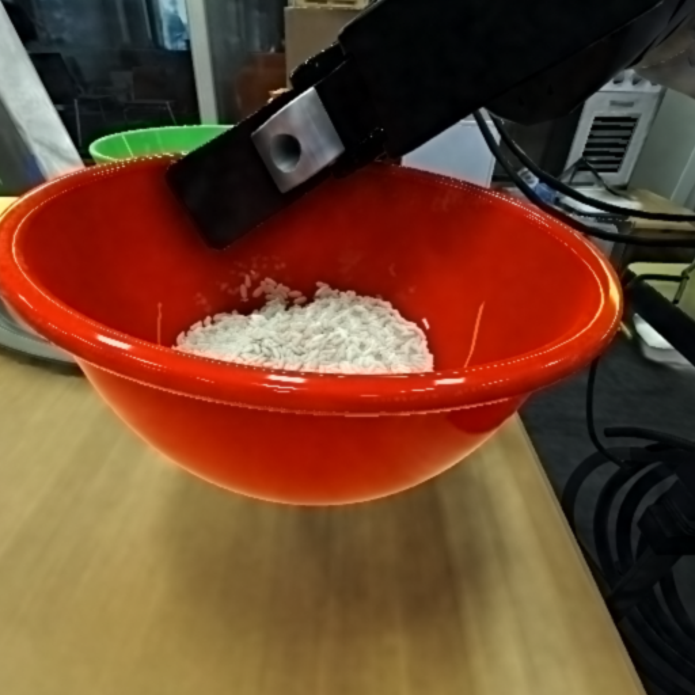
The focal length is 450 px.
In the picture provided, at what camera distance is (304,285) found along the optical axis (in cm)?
14.2

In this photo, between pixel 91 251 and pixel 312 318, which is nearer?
pixel 91 251

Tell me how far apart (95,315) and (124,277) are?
17 millimetres

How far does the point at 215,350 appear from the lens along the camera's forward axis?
11.5cm

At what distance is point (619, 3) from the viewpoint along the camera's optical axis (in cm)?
9.8

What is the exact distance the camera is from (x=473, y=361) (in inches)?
4.46

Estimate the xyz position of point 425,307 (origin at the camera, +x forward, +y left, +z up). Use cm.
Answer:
(13.1, -2.2, 1.0)

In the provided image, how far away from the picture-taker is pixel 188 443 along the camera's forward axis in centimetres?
6.2

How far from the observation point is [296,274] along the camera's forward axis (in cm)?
14.1

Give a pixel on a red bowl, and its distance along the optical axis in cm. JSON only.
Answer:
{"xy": [485, 325], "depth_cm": 11.5}

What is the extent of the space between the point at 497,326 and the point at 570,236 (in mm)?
24

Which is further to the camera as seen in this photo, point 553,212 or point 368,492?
point 553,212

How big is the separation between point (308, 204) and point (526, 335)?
73mm

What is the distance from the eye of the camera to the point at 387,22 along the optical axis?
0.100m

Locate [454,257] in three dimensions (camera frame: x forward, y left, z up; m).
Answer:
(0.126, -0.028, 0.023)

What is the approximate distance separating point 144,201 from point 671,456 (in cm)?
30.9

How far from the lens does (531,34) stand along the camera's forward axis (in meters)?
0.100

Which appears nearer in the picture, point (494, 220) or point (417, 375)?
point (417, 375)
